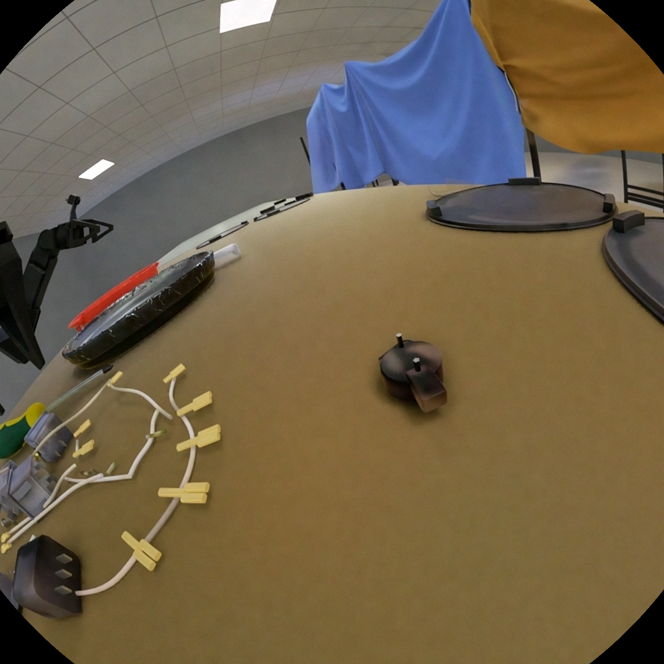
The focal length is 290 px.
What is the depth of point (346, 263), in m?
0.22
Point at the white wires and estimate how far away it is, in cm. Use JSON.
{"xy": [181, 492], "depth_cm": 7.4}
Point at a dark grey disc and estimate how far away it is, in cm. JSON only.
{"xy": [482, 210], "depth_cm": 22.4}
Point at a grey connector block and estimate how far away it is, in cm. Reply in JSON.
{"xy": [41, 485], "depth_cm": 8.2}
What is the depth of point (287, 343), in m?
0.14
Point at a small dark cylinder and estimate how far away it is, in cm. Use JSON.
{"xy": [407, 372], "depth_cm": 8.4}
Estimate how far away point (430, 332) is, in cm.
11.3
